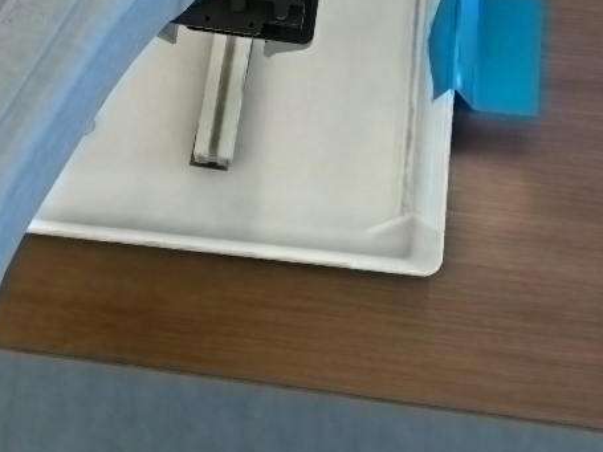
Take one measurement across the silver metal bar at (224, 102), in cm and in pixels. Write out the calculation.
Actual span ≈ 2.1 cm
Edges: (202, 98), (241, 105)
Apparent span = √((241 - 202)² + (105 - 98)²) = 40 px
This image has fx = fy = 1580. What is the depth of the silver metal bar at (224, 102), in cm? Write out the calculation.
Depth = focal length × actual span / apparent span = 1580 × 2.1 / 40 = 83.0 cm
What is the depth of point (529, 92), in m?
0.856
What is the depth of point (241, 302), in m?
0.825
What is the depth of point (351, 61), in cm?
86.4
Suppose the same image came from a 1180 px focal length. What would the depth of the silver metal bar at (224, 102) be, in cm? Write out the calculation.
Depth = focal length × actual span / apparent span = 1180 × 2.1 / 40 = 62.0 cm
